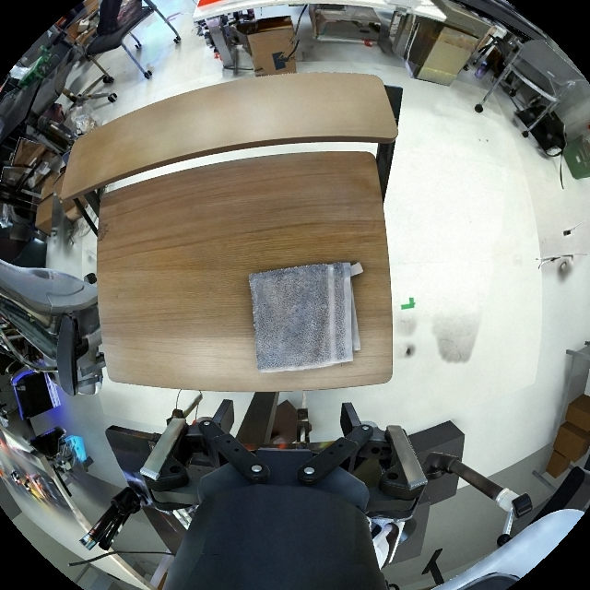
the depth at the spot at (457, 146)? Roughly 1.079 m
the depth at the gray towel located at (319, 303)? Roughly 0.406 m
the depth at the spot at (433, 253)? Roughly 1.111 m
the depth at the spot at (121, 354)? Roughly 0.453 m
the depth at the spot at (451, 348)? Roughly 1.122 m
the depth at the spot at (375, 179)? Roughly 0.423 m
